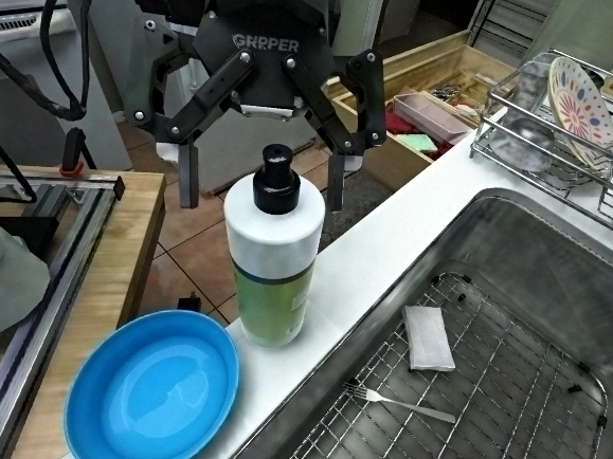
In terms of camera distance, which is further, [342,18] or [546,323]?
[342,18]

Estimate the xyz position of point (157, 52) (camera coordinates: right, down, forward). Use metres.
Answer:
(-0.079, -0.096, 0.182)

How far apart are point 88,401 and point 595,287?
26.48 inches

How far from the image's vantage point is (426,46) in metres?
0.982

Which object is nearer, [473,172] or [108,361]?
[108,361]

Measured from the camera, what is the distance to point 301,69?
18.8 centimetres

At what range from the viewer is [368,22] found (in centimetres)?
146.4

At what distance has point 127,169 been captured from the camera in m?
1.423

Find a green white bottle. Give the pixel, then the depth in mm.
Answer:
(266, 258), 197 mm

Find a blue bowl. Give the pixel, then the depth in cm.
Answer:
(147, 432), 27.6 cm

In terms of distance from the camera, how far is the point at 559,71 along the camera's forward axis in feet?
1.670

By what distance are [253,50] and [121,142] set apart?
1318 millimetres

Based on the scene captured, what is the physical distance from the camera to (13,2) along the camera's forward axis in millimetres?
871

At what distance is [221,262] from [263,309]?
4.058ft

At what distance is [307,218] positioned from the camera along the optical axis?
0.196 meters

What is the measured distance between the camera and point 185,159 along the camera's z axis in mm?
195

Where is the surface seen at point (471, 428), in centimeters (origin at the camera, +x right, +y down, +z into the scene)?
(27.0, 32.2, 50.7)

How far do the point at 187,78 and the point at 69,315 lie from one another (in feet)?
3.005

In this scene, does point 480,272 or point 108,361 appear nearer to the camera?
point 108,361
